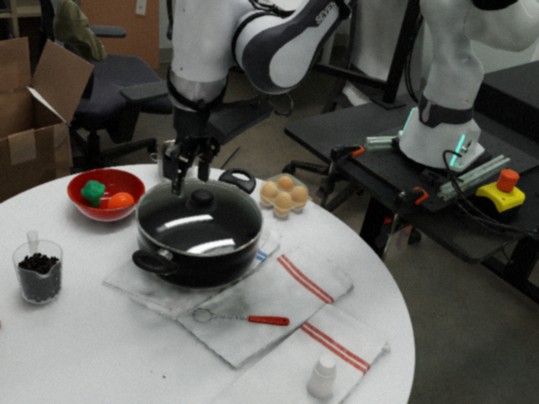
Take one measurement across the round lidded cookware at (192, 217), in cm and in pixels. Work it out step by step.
Actual span ≈ 24.3 cm
Edges: (135, 217), (263, 217)
Apparent span = 263 - 135 = 128 px
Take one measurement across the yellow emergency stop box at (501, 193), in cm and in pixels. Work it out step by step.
Actual span ≈ 8.5 cm
Edges: (487, 184), (520, 206)
Apparent span = sqrt((520 - 487)^2 + (206 - 184)^2) = 40 px
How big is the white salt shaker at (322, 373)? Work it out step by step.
Actual span ≈ 7.5 cm
Edges: (316, 398), (327, 354)
Apparent span = sqrt((327 - 316)^2 + (398 - 354)^2) = 45 px
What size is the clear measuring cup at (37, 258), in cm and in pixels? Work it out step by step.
Actual span ≈ 12.3 cm
Edges: (37, 233), (37, 303)
Apparent span = 303 - 233 = 70 px
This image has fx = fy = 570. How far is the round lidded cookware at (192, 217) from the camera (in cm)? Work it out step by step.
Distance = focal length * actual span / apparent span = 570 * 24.3 / 128 = 108.2 cm
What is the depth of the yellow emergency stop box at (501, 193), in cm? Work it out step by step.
Distance = focal length * actual span / apparent span = 570 * 8.5 / 40 = 121.1 cm
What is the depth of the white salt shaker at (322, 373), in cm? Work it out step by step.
Distance = focal length * actual span / apparent span = 570 * 7.5 / 45 = 95.0 cm
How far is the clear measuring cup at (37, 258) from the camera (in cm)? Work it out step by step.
Distance = focal length * actual span / apparent span = 570 * 12.3 / 70 = 100.2 cm
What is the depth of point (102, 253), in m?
1.133
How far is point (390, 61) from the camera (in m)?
2.197
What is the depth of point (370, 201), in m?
1.391
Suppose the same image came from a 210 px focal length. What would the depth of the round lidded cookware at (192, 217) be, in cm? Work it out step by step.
Distance = focal length * actual span / apparent span = 210 * 24.3 / 128 = 39.9 cm
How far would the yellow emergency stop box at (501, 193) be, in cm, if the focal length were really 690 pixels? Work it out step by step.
Distance = focal length * actual span / apparent span = 690 * 8.5 / 40 = 146.6 cm
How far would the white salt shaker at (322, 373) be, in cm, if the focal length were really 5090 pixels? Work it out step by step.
Distance = focal length * actual span / apparent span = 5090 * 7.5 / 45 = 848.3 cm
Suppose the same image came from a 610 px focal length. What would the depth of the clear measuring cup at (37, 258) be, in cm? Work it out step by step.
Distance = focal length * actual span / apparent span = 610 * 12.3 / 70 = 107.2 cm
